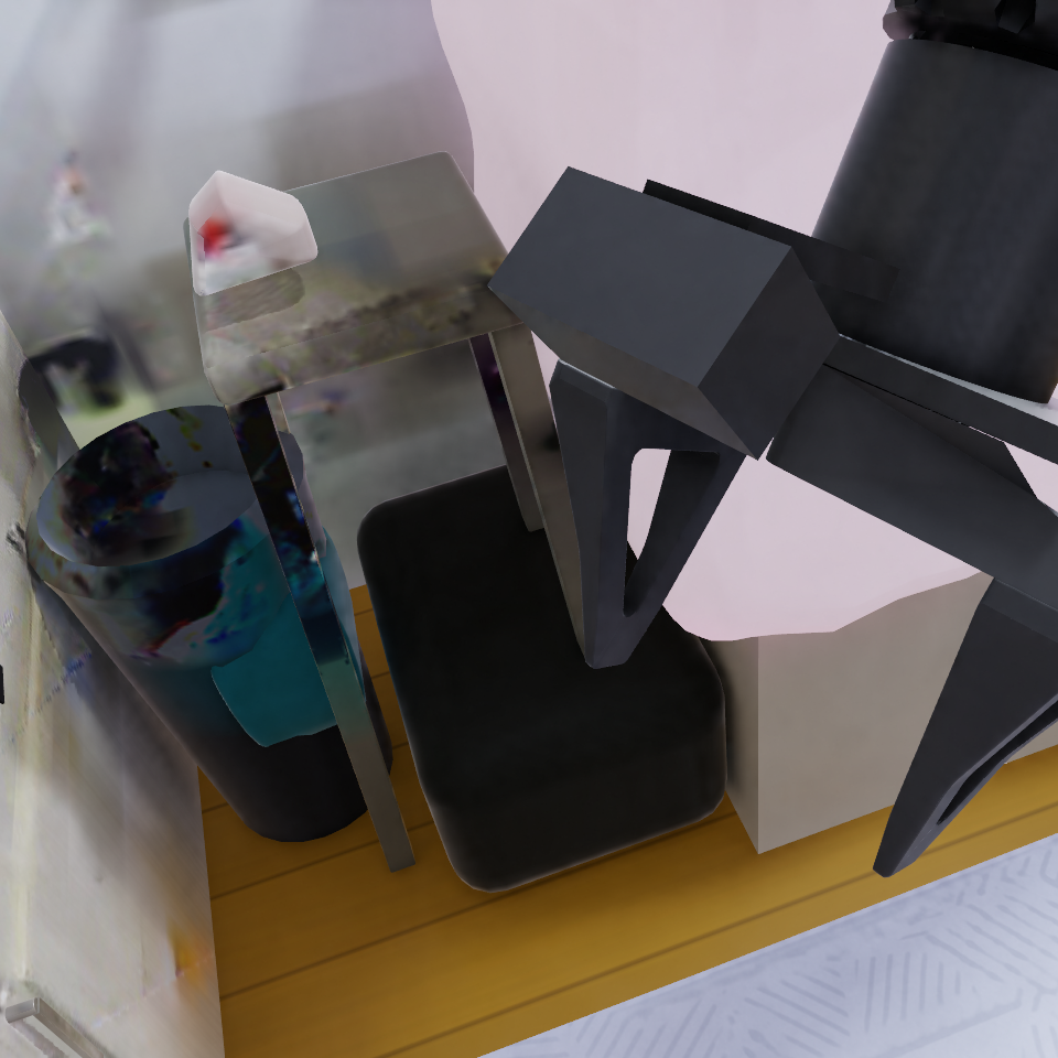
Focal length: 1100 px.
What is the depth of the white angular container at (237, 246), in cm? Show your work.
True size ≈ 8.2 cm
Edges: (190, 240), (300, 204)
Size in the image = √((300 - 190)² + (240 - 204)²) = 116 px
Distance from the camera = focal length × true size / size in the image = 1100 × 8.2 / 116 = 77.8 cm
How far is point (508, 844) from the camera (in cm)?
111.4
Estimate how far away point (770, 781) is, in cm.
111.4
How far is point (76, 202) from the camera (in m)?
1.120
